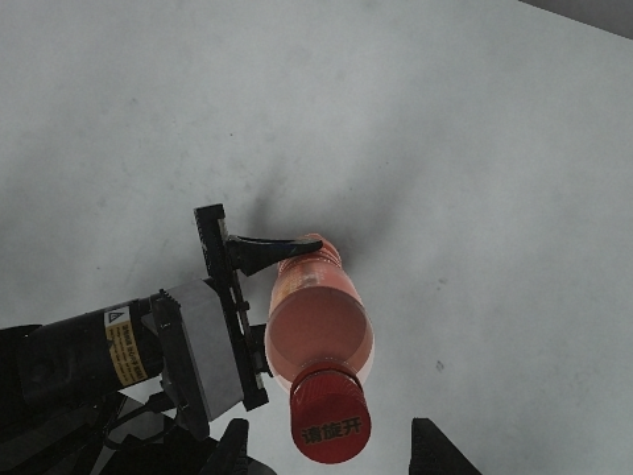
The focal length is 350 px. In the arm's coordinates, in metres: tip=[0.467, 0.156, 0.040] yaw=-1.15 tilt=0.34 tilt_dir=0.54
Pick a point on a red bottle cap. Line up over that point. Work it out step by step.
Red bottle cap: at (344, 428)
Spot straight below the gripper: (328, 431)
Error right in the image ≈ 0.006 m
Error up in the image ≈ 0.002 m
Image right, in the arm's axes = (cos(yaw), sin(yaw)) = (cos(-1.15), sin(-1.15)) = (0.408, -0.913)
Image up, in the arm's axes = (-sin(yaw), cos(yaw)) = (0.913, 0.408)
Move = error right × image right + error up × image up = 0.006 × (0.408, -0.913) + 0.002 × (0.913, 0.408) = (0.004, -0.005) m
Target = tip + move = (0.467, 0.156) + (0.004, -0.005) = (0.471, 0.151) m
Length of the move = √(0.004² + (-0.005)²) = 0.006 m
Lined up before moving (within 0.02 m)? 0.006 < 0.02, so yes
